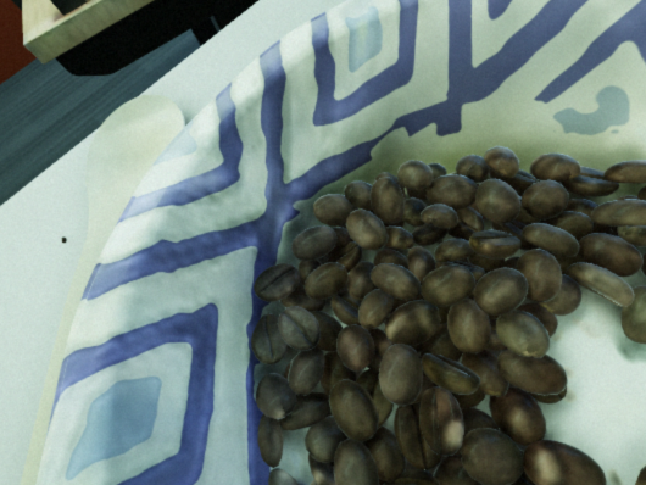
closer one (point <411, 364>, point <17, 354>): Point <411, 364>.
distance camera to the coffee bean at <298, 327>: 70 mm.
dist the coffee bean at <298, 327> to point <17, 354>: 89 mm.
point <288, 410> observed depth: 65 mm.
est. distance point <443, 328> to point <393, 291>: 13 mm.
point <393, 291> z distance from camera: 71 mm.
